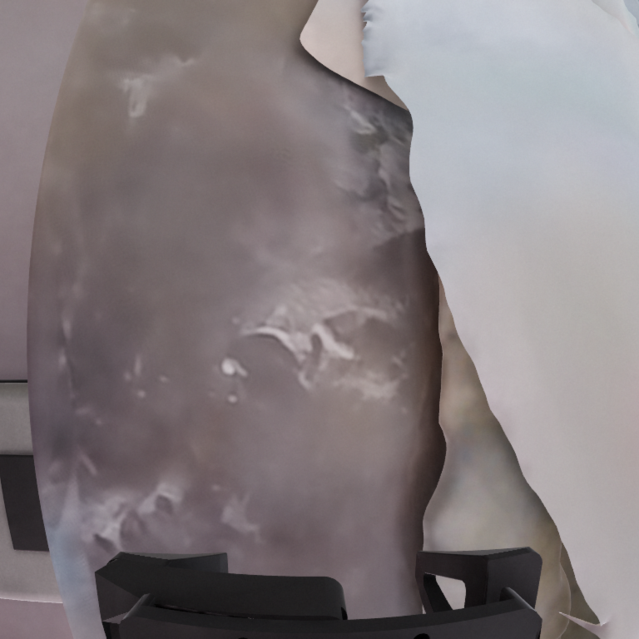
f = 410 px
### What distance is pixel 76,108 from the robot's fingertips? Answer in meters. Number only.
0.301

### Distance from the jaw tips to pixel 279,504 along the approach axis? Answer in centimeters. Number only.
5.4

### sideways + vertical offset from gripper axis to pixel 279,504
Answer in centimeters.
left: 2.4, up: 1.6

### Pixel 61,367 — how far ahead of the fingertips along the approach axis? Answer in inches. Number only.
0.6

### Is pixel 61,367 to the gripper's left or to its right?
left

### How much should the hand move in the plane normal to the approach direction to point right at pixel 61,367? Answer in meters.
left: 0.141, up: 0.093

